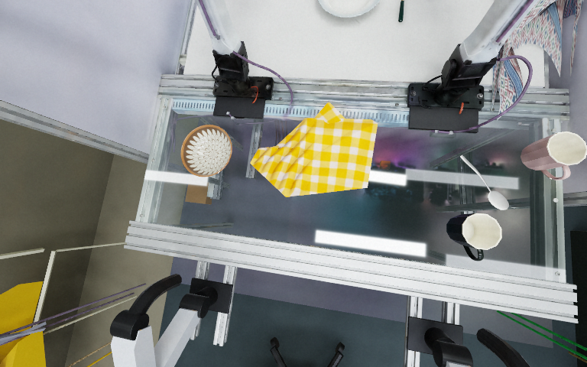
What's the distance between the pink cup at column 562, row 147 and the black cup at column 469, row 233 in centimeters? 30.6
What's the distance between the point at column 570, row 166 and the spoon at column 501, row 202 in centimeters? 21.0
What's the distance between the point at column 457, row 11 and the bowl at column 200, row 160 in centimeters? 92.2
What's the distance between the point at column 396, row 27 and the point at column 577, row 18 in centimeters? 44.8
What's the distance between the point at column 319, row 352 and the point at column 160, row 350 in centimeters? 109.6
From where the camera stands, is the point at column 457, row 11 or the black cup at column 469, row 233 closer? black cup at column 469, row 233
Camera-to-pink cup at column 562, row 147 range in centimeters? 57.3
